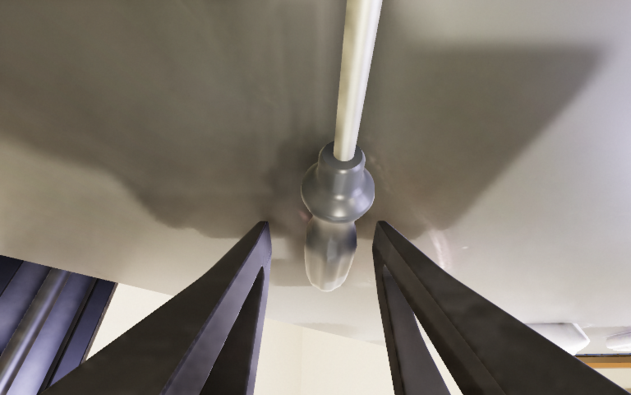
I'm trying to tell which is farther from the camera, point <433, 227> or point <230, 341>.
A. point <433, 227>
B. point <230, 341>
A
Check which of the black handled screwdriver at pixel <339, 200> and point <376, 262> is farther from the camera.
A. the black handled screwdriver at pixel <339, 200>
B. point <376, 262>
B
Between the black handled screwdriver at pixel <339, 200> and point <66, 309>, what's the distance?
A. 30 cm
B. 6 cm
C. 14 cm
A
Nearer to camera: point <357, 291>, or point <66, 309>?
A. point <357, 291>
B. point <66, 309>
A
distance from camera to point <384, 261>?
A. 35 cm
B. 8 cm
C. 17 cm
B
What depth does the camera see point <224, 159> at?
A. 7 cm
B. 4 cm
A
